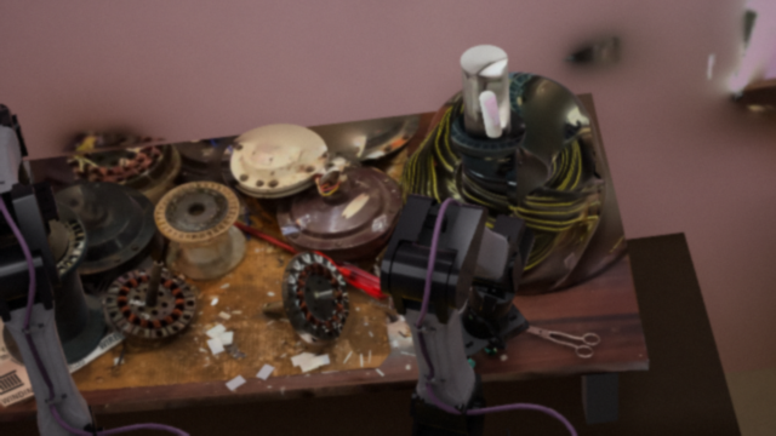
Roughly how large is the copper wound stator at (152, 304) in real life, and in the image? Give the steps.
Real size ≈ 13.8 cm
Endpoints: (110, 322), (196, 287)
Apparent size = √((196 − 110)² + (322 − 287)²) = 93 px
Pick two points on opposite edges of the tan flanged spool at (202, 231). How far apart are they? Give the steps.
Real size ≈ 15.5 cm
Endpoints: (189, 182), (216, 280)
Apparent size = √((216 − 189)² + (280 − 182)²) = 102 px
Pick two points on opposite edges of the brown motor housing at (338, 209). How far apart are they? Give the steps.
Real size ≈ 13.4 cm
Endpoints: (317, 184), (373, 249)
Apparent size = √((373 − 317)² + (249 − 184)²) = 86 px
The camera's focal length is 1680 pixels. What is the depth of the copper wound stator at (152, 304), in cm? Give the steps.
Depth = focal length × real size ÷ apparent size = 1680 × 13.8 ÷ 93 = 249.3 cm
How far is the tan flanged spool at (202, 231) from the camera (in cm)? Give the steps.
Depth = focal length × real size ÷ apparent size = 1680 × 15.5 ÷ 102 = 255.3 cm
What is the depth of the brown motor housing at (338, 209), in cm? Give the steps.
Depth = focal length × real size ÷ apparent size = 1680 × 13.4 ÷ 86 = 261.8 cm
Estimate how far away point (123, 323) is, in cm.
241.3
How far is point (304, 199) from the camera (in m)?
2.524
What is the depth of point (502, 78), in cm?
233.8
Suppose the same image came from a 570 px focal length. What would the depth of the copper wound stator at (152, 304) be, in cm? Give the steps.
Depth = focal length × real size ÷ apparent size = 570 × 13.8 ÷ 93 = 84.6 cm
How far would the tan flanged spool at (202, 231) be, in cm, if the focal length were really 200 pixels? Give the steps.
Depth = focal length × real size ÷ apparent size = 200 × 15.5 ÷ 102 = 30.4 cm
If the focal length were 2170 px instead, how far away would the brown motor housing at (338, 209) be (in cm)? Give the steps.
Depth = focal length × real size ÷ apparent size = 2170 × 13.4 ÷ 86 = 338.1 cm
